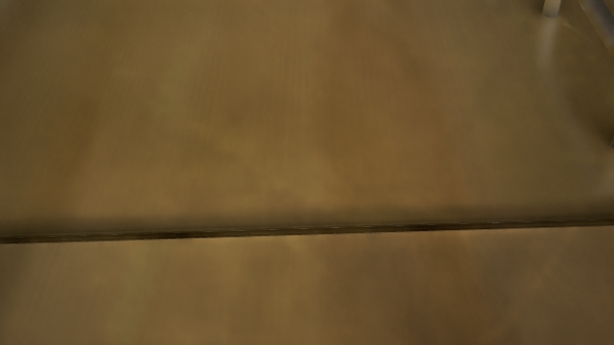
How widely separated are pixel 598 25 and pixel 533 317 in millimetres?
131

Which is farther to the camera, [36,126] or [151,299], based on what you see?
[36,126]

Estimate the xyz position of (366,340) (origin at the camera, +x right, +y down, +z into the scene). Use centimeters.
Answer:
(1.7, 4.9, 18.4)

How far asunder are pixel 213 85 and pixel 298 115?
4.6 cm

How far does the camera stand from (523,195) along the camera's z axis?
0.228 metres

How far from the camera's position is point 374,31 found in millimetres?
315

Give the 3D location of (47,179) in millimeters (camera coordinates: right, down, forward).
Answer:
(-101, 3, 248)

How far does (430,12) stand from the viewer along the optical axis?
1.068 ft

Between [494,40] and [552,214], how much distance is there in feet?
0.371

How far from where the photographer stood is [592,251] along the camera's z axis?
0.203 metres

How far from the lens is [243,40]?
1.035 ft

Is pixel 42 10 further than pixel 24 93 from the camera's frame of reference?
Yes

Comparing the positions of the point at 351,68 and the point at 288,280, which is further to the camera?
the point at 351,68

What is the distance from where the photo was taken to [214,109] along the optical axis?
10.84 inches

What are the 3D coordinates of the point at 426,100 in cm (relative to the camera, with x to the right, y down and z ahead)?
(5.1, -3.1, 27.2)

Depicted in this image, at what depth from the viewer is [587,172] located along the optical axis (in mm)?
235

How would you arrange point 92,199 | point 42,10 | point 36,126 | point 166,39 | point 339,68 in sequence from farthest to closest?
point 42,10, point 166,39, point 339,68, point 36,126, point 92,199

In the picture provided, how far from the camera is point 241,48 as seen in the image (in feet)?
1.018

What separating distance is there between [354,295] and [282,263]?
0.026 m

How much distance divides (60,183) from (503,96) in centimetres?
18.4

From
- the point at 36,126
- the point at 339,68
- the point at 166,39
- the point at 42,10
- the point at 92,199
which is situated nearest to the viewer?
the point at 92,199

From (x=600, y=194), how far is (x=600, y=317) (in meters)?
0.057

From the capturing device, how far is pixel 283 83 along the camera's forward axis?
28.7 centimetres
